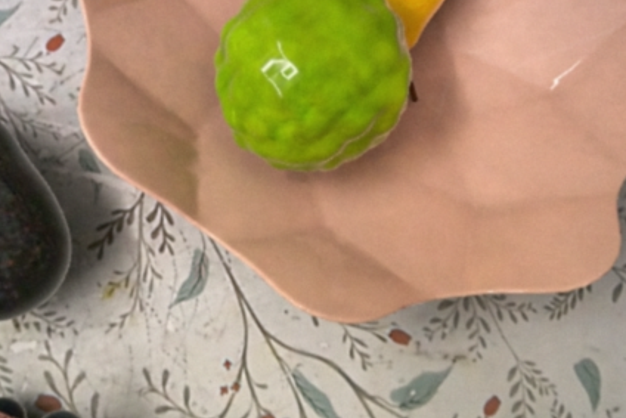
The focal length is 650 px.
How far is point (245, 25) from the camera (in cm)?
22.9
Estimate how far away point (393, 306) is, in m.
0.23
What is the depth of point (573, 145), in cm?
27.1
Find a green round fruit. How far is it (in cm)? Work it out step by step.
Pixel: (328, 58)
Edges: (221, 109), (402, 26)
Size in the image = √((402 - 221)² + (109 - 26)²) = 199 px
Physical size ≈ 7.2 cm
Distance = focal length × physical size / size in the image = 650 × 7.2 / 199 = 23.5 cm
